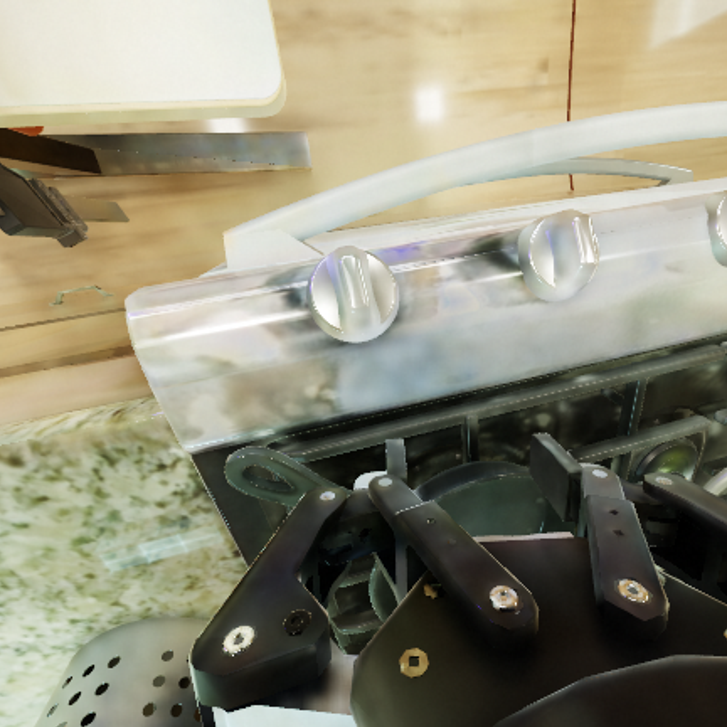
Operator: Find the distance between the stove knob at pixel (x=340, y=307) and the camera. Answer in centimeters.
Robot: roughly 18.0 centimeters
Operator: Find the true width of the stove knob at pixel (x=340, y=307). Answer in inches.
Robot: roughly 1.9 inches
